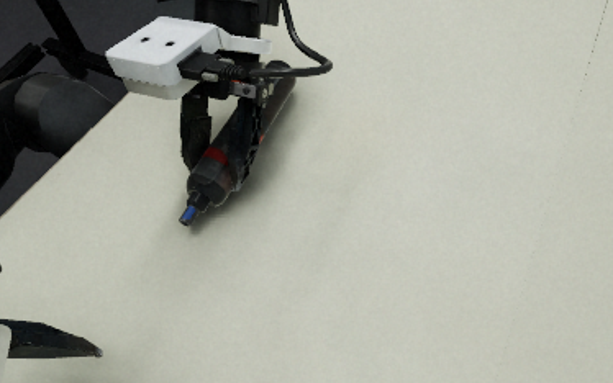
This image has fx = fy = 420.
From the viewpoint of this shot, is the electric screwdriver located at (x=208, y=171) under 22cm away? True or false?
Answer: False
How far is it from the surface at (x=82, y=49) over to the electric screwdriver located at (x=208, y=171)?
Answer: About 125.1cm
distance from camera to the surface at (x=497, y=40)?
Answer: About 46.7cm
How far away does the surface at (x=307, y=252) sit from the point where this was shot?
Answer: About 33.9cm
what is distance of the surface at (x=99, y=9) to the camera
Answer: About 165.7cm
